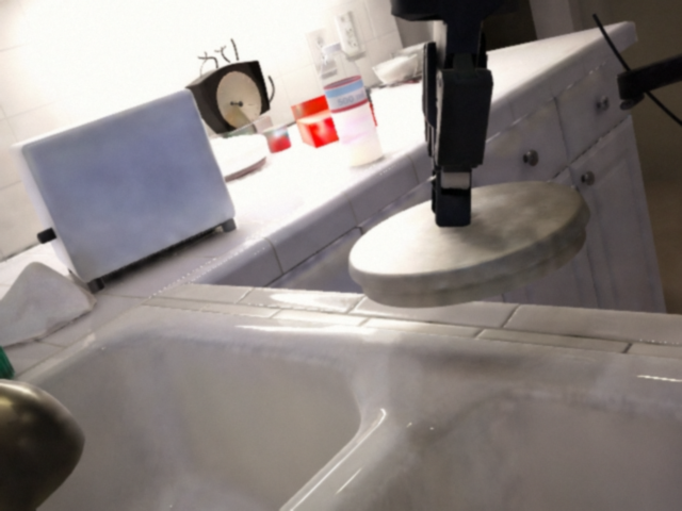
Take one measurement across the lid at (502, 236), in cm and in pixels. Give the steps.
Physical span ≈ 14.8 cm
Edges: (352, 279), (590, 212)
Span in pixels = √((590 − 352)² + (279 − 212)²) = 247 px
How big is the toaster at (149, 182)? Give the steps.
Physical span ≈ 24.5 cm
Edges: (41, 223), (216, 158)
Span in pixels = √((216 − 41)² + (223 − 158)²) = 187 px
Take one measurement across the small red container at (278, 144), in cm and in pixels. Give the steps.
Physical span ≈ 5.3 cm
Edges: (273, 126), (281, 151)
Span in pixels = √((281 − 273)² + (151 − 126)²) = 26 px
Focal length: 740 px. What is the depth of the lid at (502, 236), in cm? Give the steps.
Distance from the camera = focal length × physical span ÷ span in pixels = 740 × 14.8 ÷ 247 = 44.3 cm
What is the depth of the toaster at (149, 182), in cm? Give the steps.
Distance from the camera = focal length × physical span ÷ span in pixels = 740 × 24.5 ÷ 187 = 97.0 cm
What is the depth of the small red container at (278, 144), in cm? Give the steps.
Distance from the camera = focal length × physical span ÷ span in pixels = 740 × 5.3 ÷ 26 = 150.8 cm
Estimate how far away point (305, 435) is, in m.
0.653
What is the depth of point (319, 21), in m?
1.880
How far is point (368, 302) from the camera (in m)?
0.647
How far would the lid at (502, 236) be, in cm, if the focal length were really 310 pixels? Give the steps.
Distance from the camera = focal length × physical span ÷ span in pixels = 310 × 14.8 ÷ 247 = 18.6 cm
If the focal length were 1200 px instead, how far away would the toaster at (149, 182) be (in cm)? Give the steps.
Distance from the camera = focal length × physical span ÷ span in pixels = 1200 × 24.5 ÷ 187 = 157.2 cm
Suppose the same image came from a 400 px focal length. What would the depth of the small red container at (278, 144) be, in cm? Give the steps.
Distance from the camera = focal length × physical span ÷ span in pixels = 400 × 5.3 ÷ 26 = 81.5 cm
